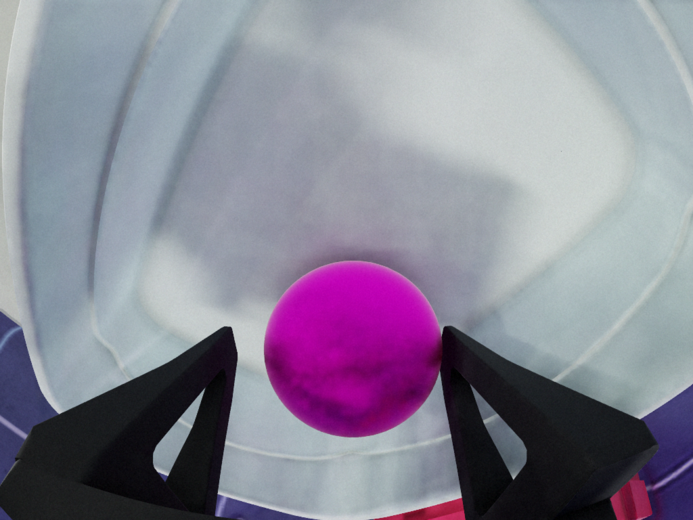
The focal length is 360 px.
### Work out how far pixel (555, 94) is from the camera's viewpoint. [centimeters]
Close to 8.5cm.

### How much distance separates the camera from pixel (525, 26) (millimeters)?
74mm or so.

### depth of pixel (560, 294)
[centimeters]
11.2cm.

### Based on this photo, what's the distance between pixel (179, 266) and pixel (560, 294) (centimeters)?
They're about 14.9cm apart.

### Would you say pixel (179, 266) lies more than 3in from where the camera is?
Yes

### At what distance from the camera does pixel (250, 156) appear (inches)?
Roughly 4.2in.

